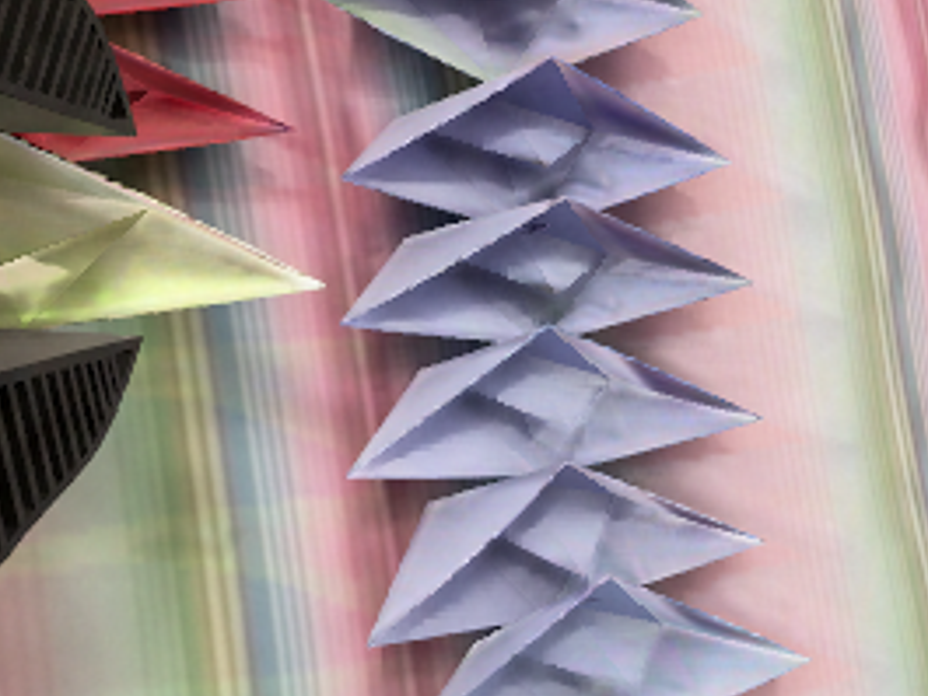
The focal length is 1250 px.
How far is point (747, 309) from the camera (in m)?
0.284
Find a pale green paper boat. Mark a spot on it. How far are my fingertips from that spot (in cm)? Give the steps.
Where the fingertips would meet: pixel (49, 232), depth ≈ 17.7 cm
Pale green paper boat: pixel (29, 243), depth ≈ 17.6 cm
Forward = object depth - fingertip depth = 17.6 - 17.7 = -0.1 cm
Right of the fingertips ≈ -0.2 cm
Down from the fingertips ≈ 0.2 cm
Distance = sqrt(forward^2 + right^2 + down^2) = sqrt((-0.1)^2 + (-0.2)^2 + 0.2^2) = 0.3 cm
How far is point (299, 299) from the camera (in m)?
0.237
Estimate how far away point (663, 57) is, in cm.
28.4
